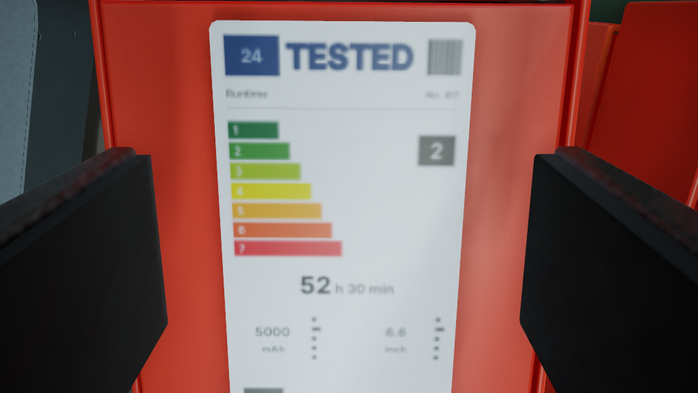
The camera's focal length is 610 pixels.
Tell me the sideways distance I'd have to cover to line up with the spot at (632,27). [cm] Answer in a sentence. The TCP must translate sideways to align with the spot at (632,27), by 7.1 cm to the right.
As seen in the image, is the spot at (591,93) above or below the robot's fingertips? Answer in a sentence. In the image, the spot at (591,93) is above the robot's fingertips.
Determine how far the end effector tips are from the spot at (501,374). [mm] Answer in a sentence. Right now, the spot at (501,374) is 59 mm from the gripper tips.
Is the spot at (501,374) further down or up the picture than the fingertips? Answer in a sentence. In the picture, the spot at (501,374) appears further down.
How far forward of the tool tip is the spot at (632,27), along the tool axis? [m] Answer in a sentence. Along the gripper's pointing direction, the spot at (632,27) lies ahead of the fingertips by 0.070 m.
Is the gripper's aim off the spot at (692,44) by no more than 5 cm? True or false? False
